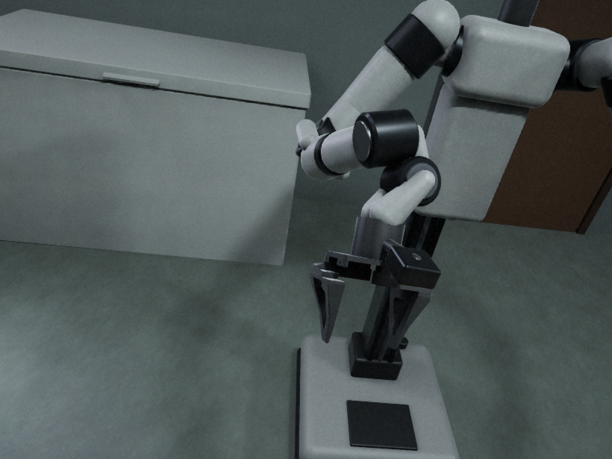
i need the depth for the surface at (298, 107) 1.79 m.
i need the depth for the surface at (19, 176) 1.93 m.
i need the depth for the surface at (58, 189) 1.97 m.
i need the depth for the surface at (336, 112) 0.78 m.
